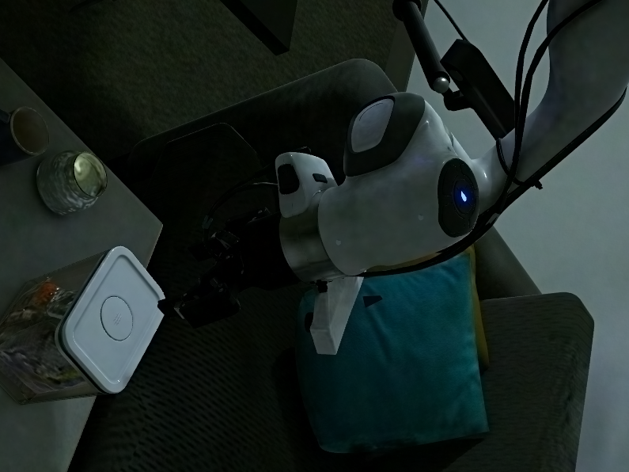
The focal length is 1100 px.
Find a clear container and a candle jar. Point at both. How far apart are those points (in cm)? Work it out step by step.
Clear container: pixel (30, 367), depth ≈ 123.1 cm
Candle jar: pixel (77, 177), depth ≈ 139.3 cm
Offset across the image ≈ 23.4 cm
Depth offset = 139.3 - 123.1 = 16.2 cm
Straight-line distance = √(offset across the image² + depth offset²) = √(23.4² + 16.2²) = 28.5 cm
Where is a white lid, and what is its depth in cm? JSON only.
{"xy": [104, 311], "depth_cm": 122.3}
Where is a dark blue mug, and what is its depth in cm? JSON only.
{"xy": [17, 126], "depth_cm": 135.8}
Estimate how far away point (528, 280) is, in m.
2.089
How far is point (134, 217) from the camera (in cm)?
153.4
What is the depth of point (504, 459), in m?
1.770
